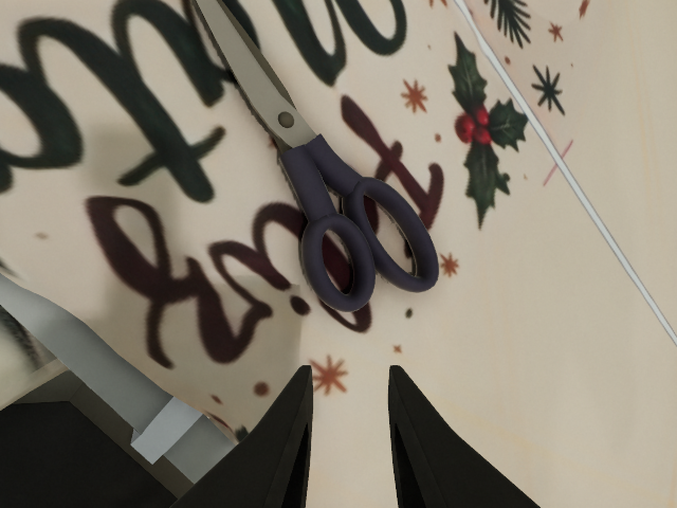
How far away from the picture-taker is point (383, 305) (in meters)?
0.207

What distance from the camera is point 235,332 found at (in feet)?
0.563

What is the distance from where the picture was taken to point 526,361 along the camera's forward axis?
25.3 cm

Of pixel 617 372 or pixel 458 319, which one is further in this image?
pixel 617 372

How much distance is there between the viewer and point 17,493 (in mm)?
547

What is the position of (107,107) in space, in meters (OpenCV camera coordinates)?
(-0.098, -0.062, 0.154)

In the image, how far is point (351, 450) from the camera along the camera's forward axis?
0.194 metres

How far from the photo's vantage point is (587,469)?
0.904 feet

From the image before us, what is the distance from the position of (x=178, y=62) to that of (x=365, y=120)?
0.098 meters

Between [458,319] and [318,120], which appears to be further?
[458,319]

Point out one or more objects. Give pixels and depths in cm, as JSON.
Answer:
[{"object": "purple handled scissors", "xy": [310, 149], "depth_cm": 17.6}]

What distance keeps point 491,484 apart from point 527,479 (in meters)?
0.250

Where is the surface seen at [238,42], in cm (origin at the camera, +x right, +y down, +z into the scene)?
(-4.6, -9.8, 16.9)

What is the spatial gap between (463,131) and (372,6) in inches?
3.67

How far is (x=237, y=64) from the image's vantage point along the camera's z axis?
168 millimetres

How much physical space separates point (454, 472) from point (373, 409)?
152mm

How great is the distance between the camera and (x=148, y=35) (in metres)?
0.162

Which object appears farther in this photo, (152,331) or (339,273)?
(339,273)
